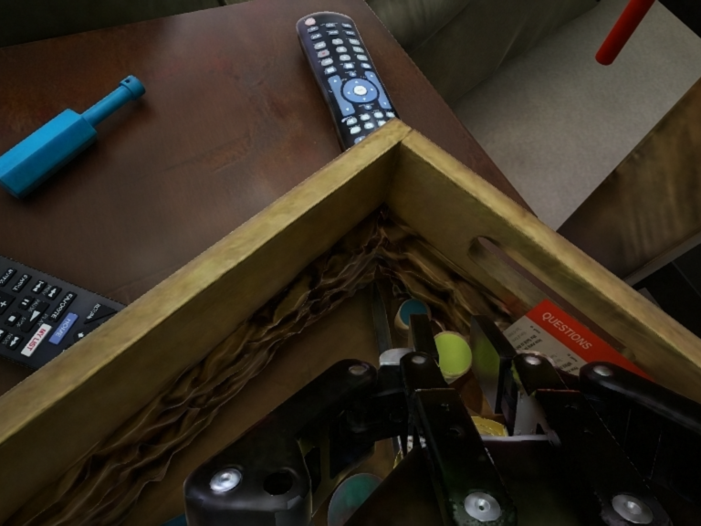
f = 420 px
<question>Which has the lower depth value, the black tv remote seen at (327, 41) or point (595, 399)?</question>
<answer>Point (595, 399)</answer>
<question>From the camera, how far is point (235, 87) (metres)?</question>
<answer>0.337 metres</answer>
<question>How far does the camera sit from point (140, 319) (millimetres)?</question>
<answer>127 millimetres</answer>
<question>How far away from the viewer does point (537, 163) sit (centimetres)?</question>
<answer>108.2 centimetres</answer>
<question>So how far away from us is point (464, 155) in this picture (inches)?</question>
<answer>12.8 inches</answer>
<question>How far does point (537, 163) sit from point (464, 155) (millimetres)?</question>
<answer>880 millimetres</answer>
